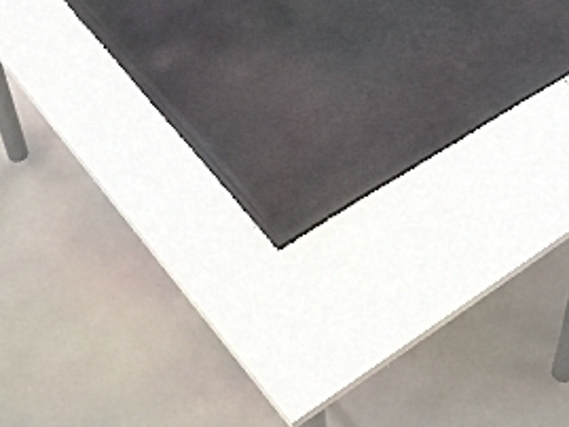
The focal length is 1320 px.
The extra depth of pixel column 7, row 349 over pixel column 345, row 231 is 0.75 m.
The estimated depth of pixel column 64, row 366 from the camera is 2.86 m.
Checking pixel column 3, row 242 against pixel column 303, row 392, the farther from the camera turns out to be pixel column 3, row 242.
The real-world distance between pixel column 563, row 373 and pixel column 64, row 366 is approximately 1.06 m.
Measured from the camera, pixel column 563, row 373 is 2.75 m away.
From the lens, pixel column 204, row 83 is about 2.33 m away.
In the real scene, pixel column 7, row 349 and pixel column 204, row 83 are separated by 0.89 m, point to point.
